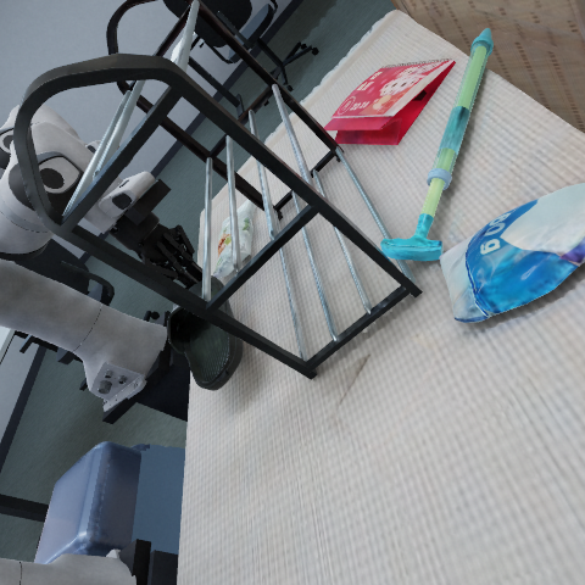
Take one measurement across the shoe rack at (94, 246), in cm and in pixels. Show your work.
Real size ≈ 39.4 cm
Edge pixels: (74, 63), (345, 343)
Size in pixels = √((345 - 74)² + (343 - 63)²) = 390 px
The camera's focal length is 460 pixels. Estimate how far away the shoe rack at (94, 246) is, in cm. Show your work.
Distance from the camera = focal length · real size / size in pixels = 460 · 39.4 / 390 = 46.5 cm
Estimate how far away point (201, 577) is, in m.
0.563
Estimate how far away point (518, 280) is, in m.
0.426
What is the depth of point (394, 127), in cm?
74.7
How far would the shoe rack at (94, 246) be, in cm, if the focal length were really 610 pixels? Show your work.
Distance from the camera = focal length · real size / size in pixels = 610 · 39.4 / 390 = 61.6 cm
